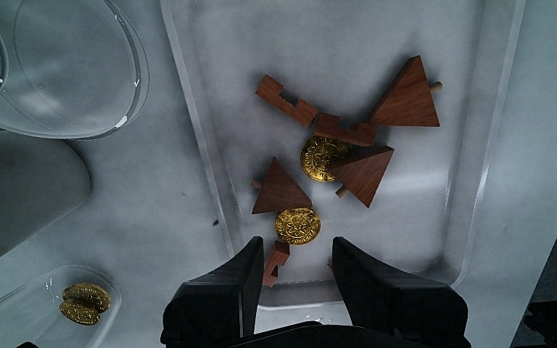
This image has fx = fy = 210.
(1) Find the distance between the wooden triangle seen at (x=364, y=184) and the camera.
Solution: 0.139m or so.
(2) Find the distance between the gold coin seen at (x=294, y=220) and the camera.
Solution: 0.159m or so.
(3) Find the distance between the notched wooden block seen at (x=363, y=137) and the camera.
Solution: 0.125m or so.
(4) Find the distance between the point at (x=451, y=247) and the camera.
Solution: 0.160m or so.
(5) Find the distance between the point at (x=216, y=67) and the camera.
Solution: 0.126m or so.
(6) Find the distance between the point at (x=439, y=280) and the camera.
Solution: 0.168m or so.
